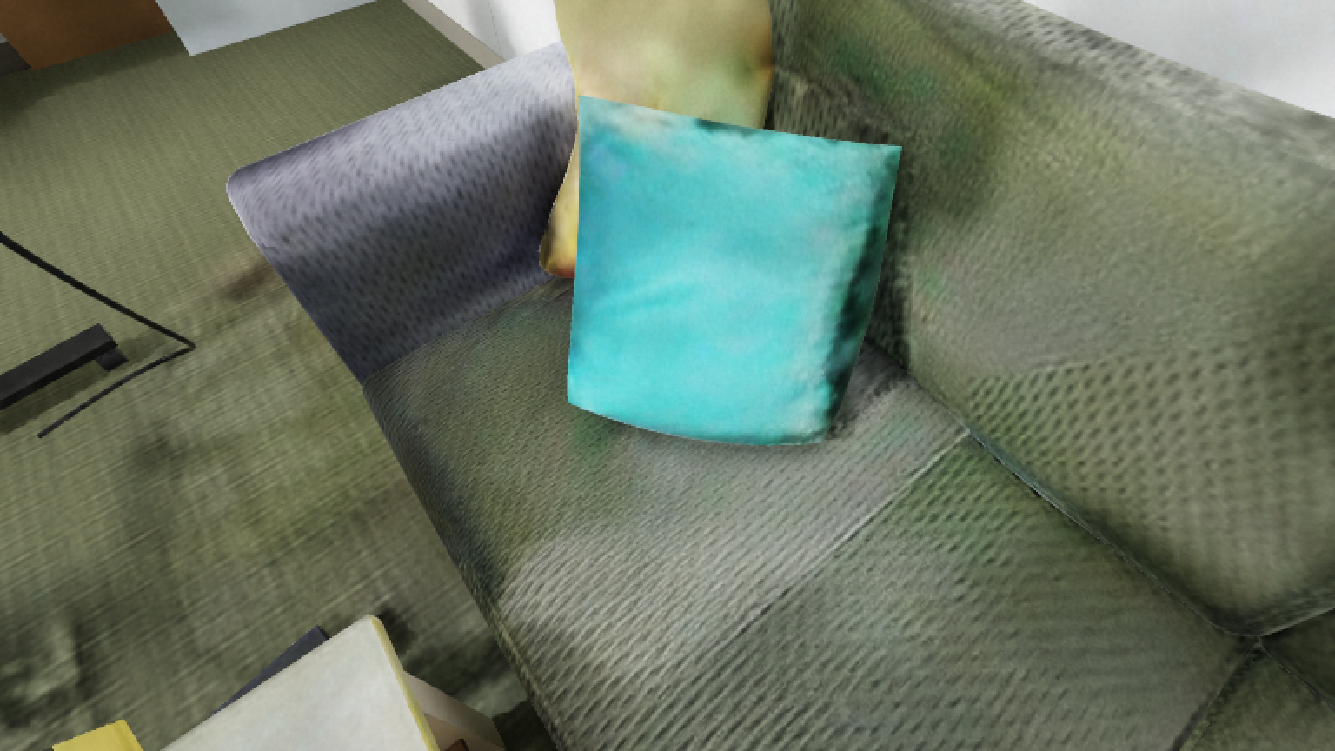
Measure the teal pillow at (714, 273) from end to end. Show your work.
Physical span ≈ 29.3 cm
Edge pixels: (688, 437), (739, 125)
Span in pixels = sqrt((739 - 688)^2 + (437 - 125)^2) = 316 px
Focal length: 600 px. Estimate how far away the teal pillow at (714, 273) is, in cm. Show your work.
Distance = focal length * physical span / span in pixels = 600 * 29.3 / 316 = 55.6 cm
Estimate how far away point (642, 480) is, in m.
0.612
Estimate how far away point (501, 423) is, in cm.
65.9
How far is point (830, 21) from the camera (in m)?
0.609
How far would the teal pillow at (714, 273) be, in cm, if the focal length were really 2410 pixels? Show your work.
Distance = focal length * physical span / span in pixels = 2410 * 29.3 / 316 = 223.5 cm
